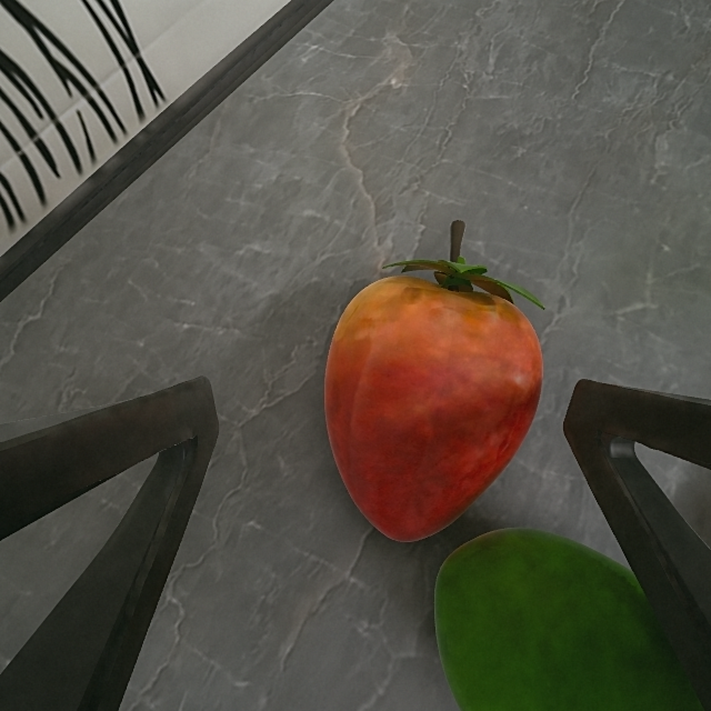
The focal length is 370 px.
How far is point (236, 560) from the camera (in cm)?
12.0
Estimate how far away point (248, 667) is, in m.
0.112
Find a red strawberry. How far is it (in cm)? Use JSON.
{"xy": [449, 354], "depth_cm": 8.2}
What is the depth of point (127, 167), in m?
0.196
